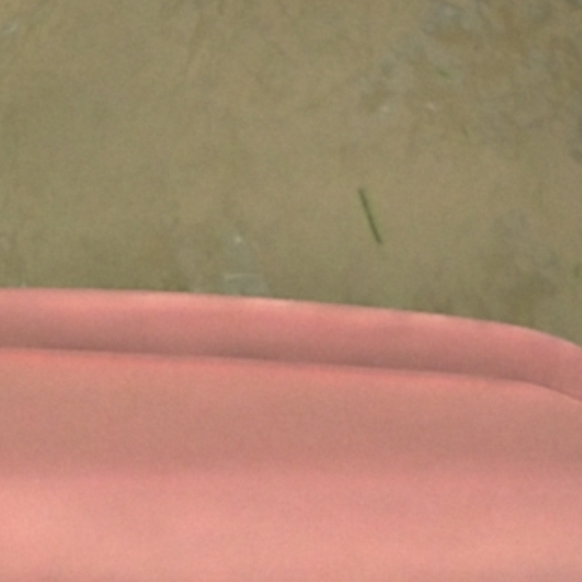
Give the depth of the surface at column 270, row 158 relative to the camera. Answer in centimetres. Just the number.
19.9
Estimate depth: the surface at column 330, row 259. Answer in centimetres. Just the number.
19.6
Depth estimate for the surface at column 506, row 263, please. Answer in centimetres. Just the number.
20.2
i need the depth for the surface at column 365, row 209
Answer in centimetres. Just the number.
20.0
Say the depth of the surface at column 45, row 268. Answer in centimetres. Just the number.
18.7
